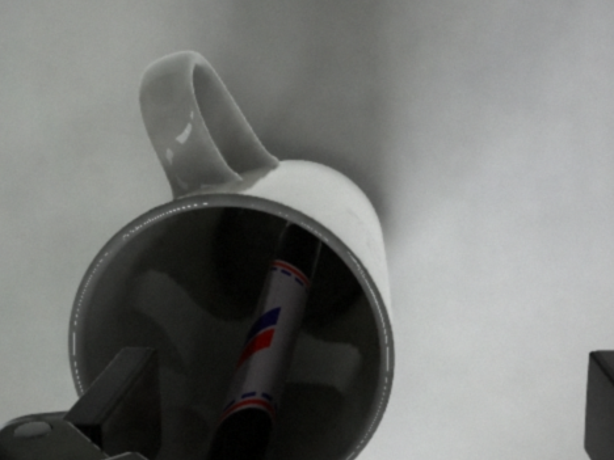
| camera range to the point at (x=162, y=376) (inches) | 10.0 |
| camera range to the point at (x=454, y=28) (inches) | 12.1 |
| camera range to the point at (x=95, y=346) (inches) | 8.8 |
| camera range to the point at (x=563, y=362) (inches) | 13.0 |
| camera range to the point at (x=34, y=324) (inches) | 14.0 |
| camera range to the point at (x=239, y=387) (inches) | 9.0 |
